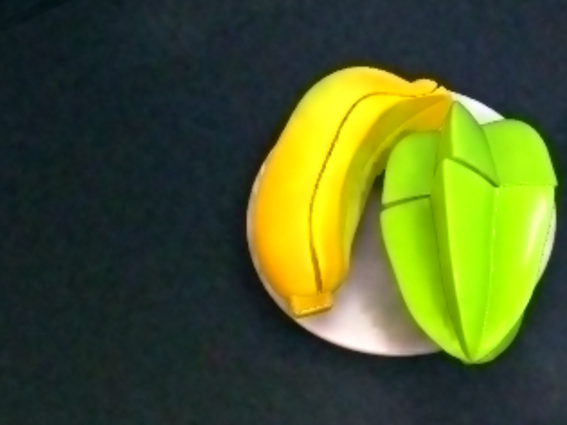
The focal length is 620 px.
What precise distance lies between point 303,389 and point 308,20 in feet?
0.513

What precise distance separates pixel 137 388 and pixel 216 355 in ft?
0.086

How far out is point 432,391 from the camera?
0.179 meters

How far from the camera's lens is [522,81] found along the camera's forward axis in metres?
0.226

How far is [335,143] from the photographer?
0.595 ft

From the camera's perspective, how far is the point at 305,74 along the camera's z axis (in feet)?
0.822

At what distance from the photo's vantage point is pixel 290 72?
25.3 cm

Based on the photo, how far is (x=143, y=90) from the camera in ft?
0.867

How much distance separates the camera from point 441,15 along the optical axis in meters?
0.251

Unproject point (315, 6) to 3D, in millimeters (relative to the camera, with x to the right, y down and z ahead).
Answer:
(15, -90, 268)

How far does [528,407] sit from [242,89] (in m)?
0.161

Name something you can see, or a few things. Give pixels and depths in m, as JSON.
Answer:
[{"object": "green toy", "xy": [463, 272], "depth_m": 0.143}, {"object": "yellow toy fruit", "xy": [323, 148], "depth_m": 0.180}]

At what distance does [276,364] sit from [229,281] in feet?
0.111

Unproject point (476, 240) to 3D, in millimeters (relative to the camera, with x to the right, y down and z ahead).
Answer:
(48, 7, 149)

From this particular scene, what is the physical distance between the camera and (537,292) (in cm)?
18.6
